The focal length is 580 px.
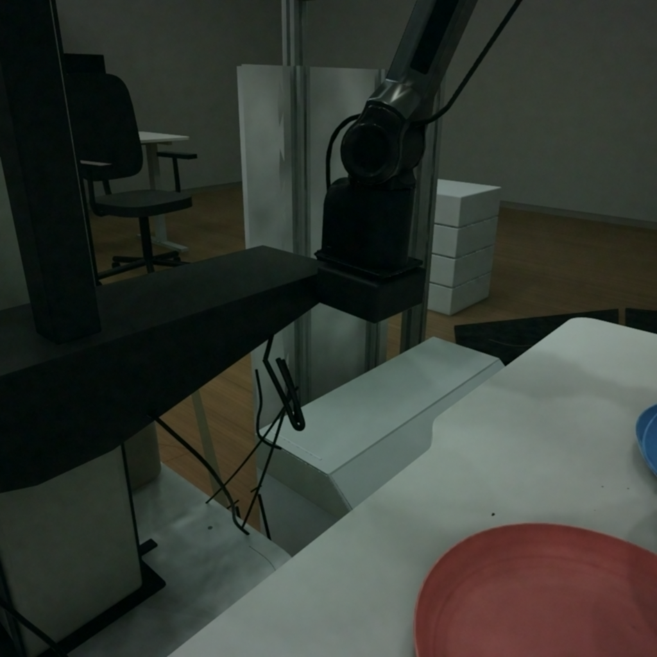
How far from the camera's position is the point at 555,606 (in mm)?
374

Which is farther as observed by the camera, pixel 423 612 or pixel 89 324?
pixel 89 324

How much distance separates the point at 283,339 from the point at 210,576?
2.209 feet

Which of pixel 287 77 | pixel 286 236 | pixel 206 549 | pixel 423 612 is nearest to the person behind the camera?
pixel 423 612

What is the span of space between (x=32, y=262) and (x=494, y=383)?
1.595 ft

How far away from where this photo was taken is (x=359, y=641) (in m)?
0.354

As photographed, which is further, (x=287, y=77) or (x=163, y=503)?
(x=287, y=77)

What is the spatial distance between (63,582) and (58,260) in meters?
0.424

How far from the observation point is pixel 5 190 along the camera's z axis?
1.681ft

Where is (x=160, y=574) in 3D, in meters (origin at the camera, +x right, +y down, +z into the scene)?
(-0.230, 0.337, 0.787)

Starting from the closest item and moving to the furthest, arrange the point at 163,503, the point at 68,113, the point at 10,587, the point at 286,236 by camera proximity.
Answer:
the point at 68,113, the point at 10,587, the point at 163,503, the point at 286,236

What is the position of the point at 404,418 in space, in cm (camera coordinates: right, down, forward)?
(16.9, 20.1, 128.3)

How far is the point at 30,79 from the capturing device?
398mm

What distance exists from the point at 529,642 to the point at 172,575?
569 mm

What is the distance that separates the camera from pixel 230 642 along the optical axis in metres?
0.352

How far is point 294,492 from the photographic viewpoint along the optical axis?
1.194 meters

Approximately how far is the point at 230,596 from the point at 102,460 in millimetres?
255

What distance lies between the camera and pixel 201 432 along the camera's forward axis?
1.907 m

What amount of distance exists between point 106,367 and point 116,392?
4.5 centimetres

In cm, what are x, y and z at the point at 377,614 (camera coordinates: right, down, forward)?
(3.2, 18.5, 37.1)

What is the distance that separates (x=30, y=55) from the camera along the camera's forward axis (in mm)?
394

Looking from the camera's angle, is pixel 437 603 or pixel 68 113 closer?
pixel 437 603

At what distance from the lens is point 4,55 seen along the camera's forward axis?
38.3cm
